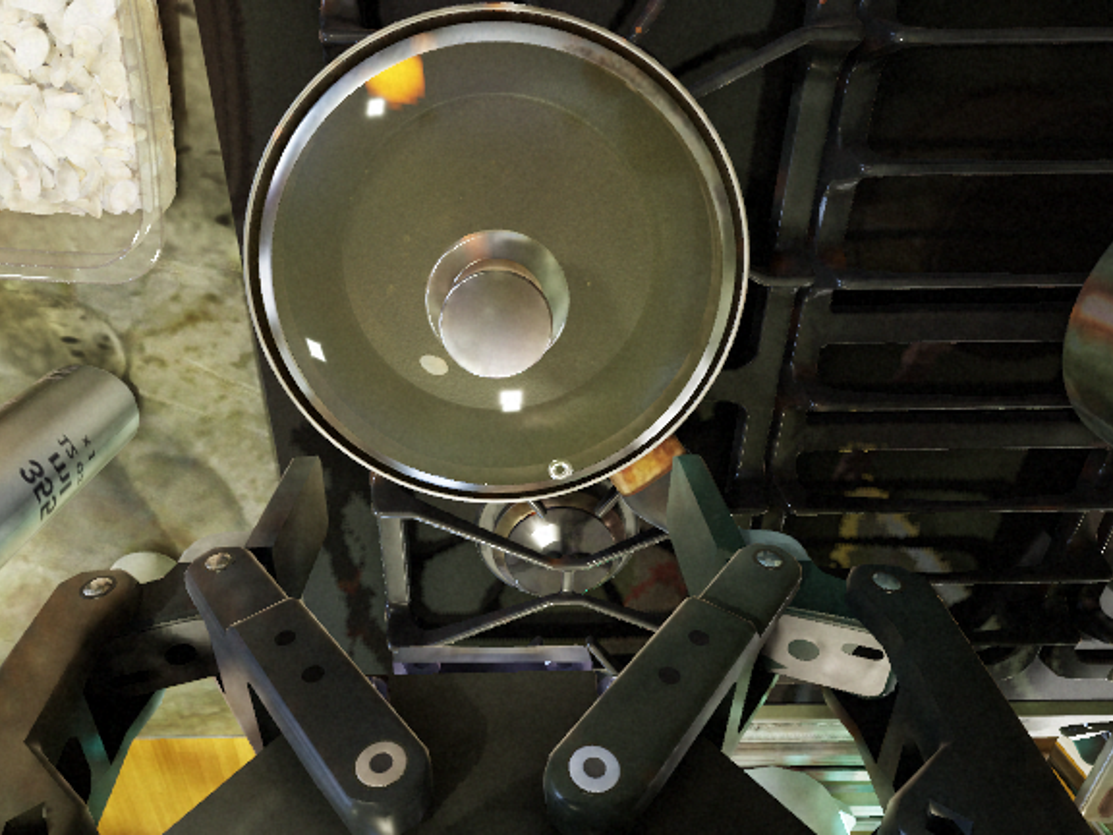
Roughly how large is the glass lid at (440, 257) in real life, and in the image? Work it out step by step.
True size ≈ 18.7 cm
Opposite edges: (259, 257), (735, 257)
Apparent size = 735 − 259 = 476 px
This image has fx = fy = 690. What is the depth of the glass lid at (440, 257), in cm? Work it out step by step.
Depth = focal length × true size ÷ apparent size = 690 × 18.7 ÷ 476 = 27.1 cm
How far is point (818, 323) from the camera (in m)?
0.356
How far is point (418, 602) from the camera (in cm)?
47.6
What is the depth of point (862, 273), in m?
0.327
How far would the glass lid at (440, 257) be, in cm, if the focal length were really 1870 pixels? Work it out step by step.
Depth = focal length × true size ÷ apparent size = 1870 × 18.7 ÷ 476 = 73.5 cm
